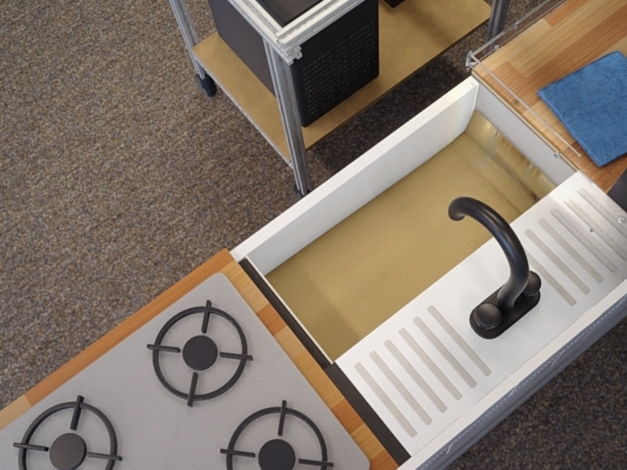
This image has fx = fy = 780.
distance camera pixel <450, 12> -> 1.32 metres
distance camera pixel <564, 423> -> 1.21 metres
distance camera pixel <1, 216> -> 1.44 metres
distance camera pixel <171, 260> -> 1.37 metres
